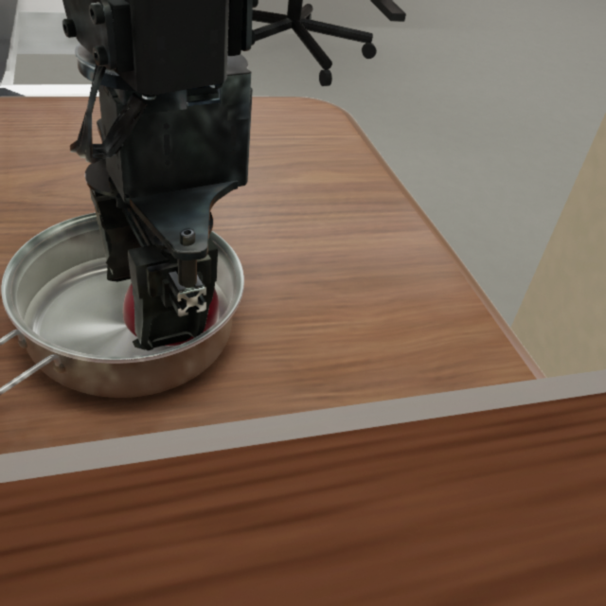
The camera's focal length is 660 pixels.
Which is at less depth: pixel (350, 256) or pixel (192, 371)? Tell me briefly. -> Closer: pixel (192, 371)
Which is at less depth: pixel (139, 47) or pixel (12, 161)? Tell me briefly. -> Closer: pixel (139, 47)
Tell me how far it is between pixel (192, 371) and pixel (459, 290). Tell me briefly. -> It's about 0.15 metres.
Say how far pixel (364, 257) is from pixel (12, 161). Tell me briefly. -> It comes to 0.21 metres.
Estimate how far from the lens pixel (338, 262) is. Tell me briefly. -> Close to 0.34 metres.
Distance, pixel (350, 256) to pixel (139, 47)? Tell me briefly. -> Close to 0.19 metres.
